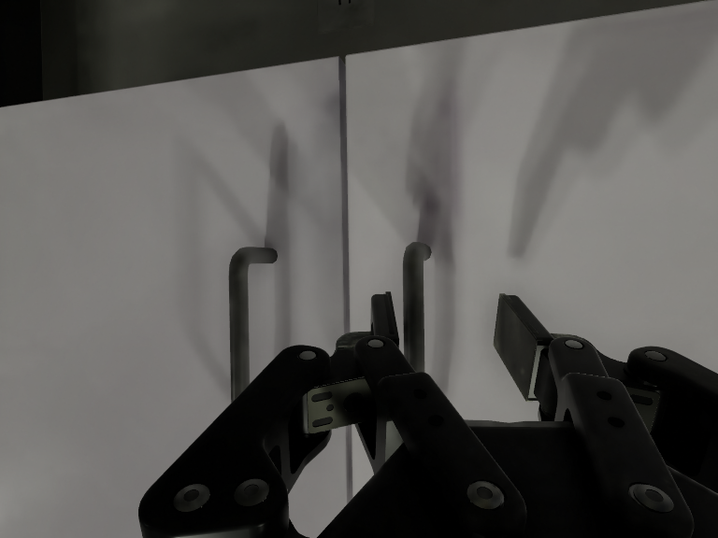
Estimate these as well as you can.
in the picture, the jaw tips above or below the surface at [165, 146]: Below.
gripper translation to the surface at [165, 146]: Left: 13.4 centimeters, up: 5.8 centimeters and forward: 8.5 centimeters.
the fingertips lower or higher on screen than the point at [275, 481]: Higher.
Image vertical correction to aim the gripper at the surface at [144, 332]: Down.
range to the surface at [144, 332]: 23.6 centimeters.
